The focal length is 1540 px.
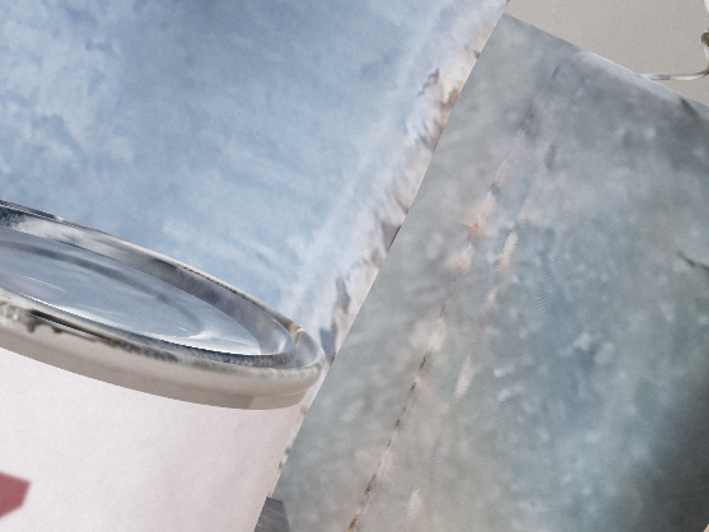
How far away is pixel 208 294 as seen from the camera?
36.7cm

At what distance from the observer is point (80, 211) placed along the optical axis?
695 millimetres

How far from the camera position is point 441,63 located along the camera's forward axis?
713 mm

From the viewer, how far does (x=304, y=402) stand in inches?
28.83

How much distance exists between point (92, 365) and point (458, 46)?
460mm

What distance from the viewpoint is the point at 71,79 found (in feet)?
2.242

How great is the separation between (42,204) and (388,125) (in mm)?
162

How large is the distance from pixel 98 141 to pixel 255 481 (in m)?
0.401

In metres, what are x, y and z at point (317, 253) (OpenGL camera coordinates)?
(-0.017, 0.006, -0.720)

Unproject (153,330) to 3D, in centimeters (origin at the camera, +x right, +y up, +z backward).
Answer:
(-4.2, -1.3, -31.8)

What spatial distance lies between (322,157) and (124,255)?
34.4cm

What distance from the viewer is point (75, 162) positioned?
0.690m

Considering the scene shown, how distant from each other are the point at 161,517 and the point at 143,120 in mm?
419

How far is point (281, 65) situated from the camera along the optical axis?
0.700m

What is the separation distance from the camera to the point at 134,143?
27.33 inches

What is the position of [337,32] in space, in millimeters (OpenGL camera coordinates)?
(-8, 105, -702)

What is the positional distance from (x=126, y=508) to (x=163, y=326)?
50 millimetres

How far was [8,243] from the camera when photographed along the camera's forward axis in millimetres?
346
